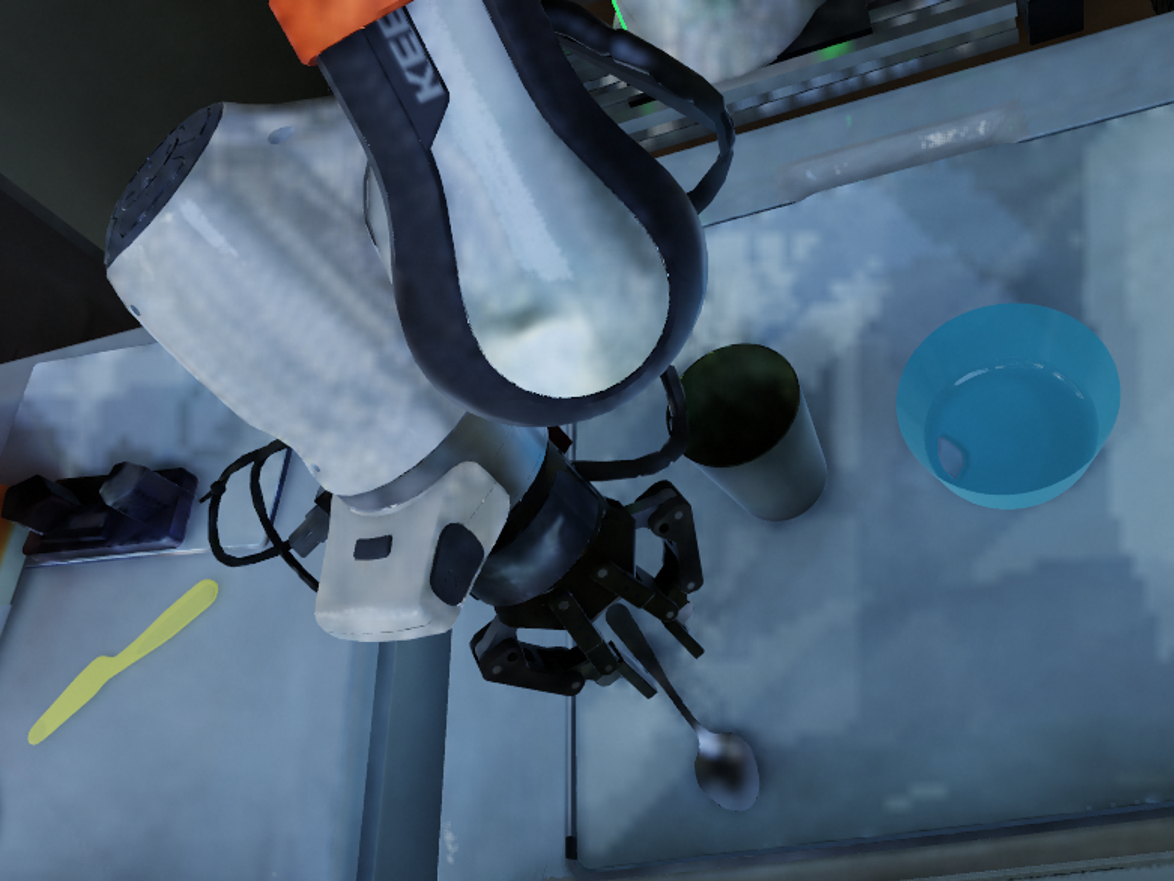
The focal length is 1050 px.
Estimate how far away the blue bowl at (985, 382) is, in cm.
58.5
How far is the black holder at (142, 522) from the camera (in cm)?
76.0
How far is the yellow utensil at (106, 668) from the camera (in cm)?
75.0
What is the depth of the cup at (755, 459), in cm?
63.5
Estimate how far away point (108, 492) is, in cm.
75.2
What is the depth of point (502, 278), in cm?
30.2
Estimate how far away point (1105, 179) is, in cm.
67.8
